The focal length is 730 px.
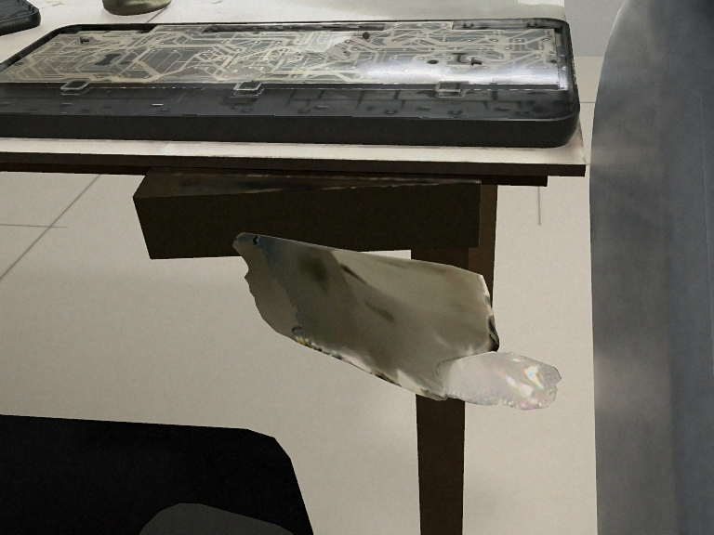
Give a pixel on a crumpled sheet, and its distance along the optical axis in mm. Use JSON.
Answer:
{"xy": [437, 313], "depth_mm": 438}

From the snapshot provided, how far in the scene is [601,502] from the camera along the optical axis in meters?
0.291

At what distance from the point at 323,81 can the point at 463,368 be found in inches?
9.12

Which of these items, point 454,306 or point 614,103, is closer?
point 614,103

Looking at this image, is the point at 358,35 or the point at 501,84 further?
the point at 358,35

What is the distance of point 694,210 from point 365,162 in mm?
278

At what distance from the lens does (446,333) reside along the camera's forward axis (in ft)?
1.420

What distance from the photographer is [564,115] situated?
0.455 metres

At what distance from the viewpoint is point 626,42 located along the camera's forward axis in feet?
0.841

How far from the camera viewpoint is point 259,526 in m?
0.252

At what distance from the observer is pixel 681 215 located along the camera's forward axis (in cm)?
20.2

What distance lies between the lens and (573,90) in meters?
0.474

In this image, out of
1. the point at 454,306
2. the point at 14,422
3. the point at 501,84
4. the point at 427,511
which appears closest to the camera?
the point at 454,306

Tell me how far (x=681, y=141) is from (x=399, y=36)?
1.356 ft

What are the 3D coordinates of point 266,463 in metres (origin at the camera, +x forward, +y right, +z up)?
(0.601, -0.074, -0.161)

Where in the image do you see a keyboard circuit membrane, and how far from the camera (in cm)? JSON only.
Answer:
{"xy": [411, 49], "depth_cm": 55.9}

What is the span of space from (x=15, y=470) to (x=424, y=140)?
440 mm

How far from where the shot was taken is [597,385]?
30.2 cm

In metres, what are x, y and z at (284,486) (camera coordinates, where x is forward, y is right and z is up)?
(0.582, -0.057, -0.174)
